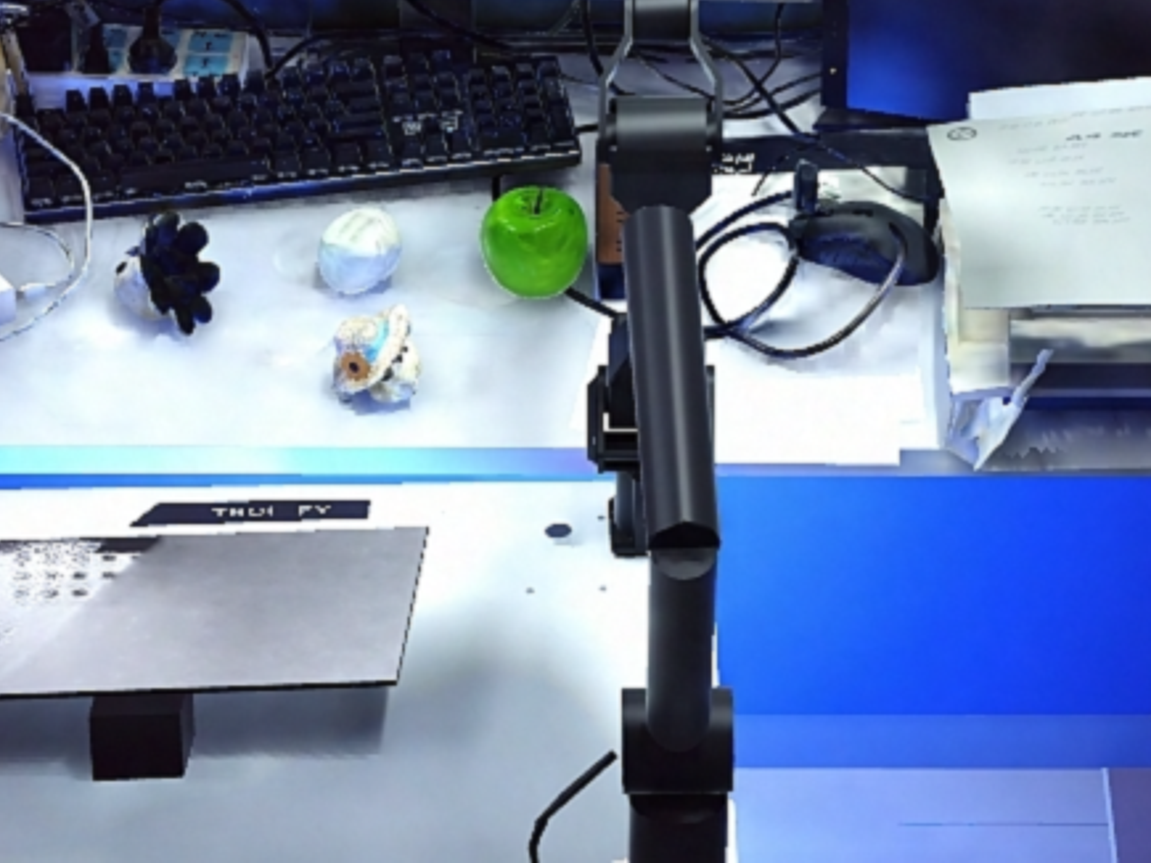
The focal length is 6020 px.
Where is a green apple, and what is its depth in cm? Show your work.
Position in the image: (541, 239)
Endpoints: (533, 188), (533, 299)
Size in pixels = 299 - 188 = 111 px
Physical size ~ 8.4 cm
Distance from the camera = focal length * physical size / size in pixels = 6020 * 8.4 / 111 = 455.6 cm
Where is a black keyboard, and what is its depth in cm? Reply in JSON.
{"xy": [271, 152], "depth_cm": 463.5}
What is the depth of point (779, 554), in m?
5.15
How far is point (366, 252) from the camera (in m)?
4.51
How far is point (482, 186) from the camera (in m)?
4.66
